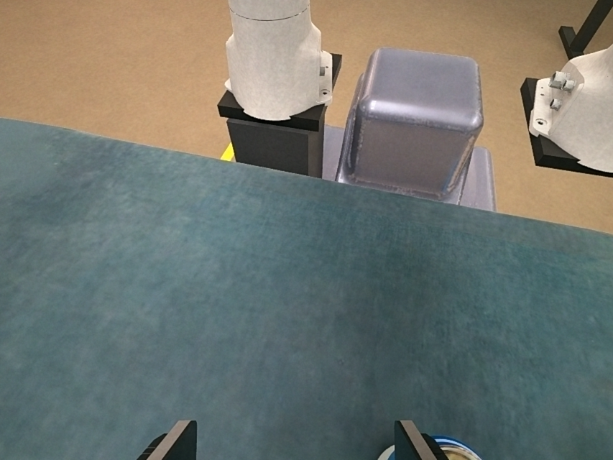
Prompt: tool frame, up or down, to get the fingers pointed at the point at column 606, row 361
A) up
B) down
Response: B

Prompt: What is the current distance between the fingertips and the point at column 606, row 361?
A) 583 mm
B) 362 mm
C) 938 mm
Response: B

